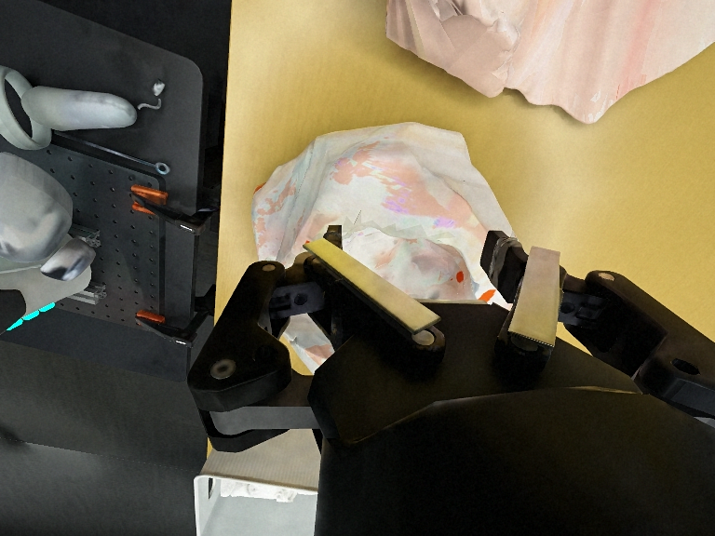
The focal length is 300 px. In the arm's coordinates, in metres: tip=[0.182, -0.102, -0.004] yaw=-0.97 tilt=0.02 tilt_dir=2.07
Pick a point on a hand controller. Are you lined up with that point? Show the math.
Hand controller: at (69, 102)
Going straight down, the gripper lands at: (397, 190)
Error right in the picture ≈ -0.364 m
Error up in the picture ≈ 0.053 m
Picture right, in the arm's axes = (cos(yaw), sin(yaw)) = (cos(-0.97), sin(-0.97)) = (0.565, -0.825)
Picture up, in the arm's axes = (-sin(yaw), cos(yaw)) = (0.825, 0.565)
Move = error right · picture right + error up · picture up = -0.364 · (0.565, -0.825) + 0.053 · (0.825, 0.565) = (-0.162, 0.330) m
Goal = tip + move = (0.182, -0.102) + (-0.162, 0.330) = (0.020, 0.228) m
Length of the move = √((-0.162)² + 0.330²) = 0.368 m
Lined up (within 0.02 m)? 0.368 ≥ 0.02, so no
